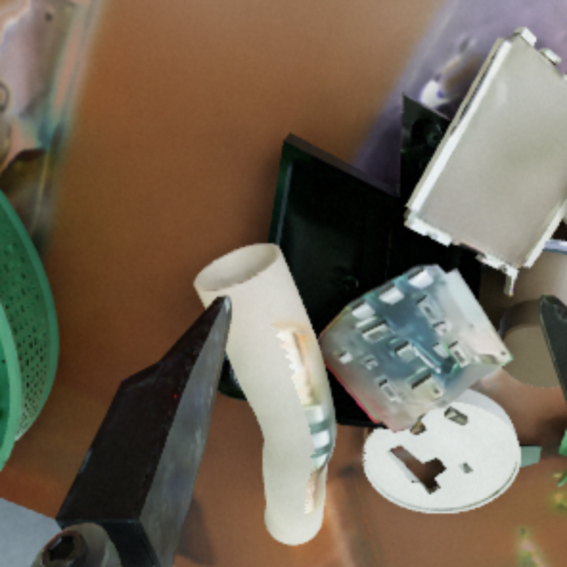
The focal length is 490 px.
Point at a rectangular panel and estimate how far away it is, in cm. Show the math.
Pixel: (521, 142)
Opposite edges: (458, 244), (564, 73)
Apparent size = √((564 − 458)² + (244 − 73)²) = 201 px
True size ≈ 7.1 cm
Depth = focal length × true size / apparent size = 490 × 7.1 / 201 = 17.3 cm
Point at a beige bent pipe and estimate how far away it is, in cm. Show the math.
Pixel: (286, 334)
Opposite edges: (249, 402), (327, 378)
Apparent size = √((327 − 249)² + (402 − 378)²) = 82 px
True size ≈ 3.0 cm
Depth = focal length × true size / apparent size = 490 × 3.0 / 82 = 17.9 cm
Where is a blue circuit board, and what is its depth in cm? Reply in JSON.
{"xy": [416, 345], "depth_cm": 19.5}
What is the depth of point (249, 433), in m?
0.274
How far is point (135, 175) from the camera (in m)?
0.213
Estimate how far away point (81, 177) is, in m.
0.215
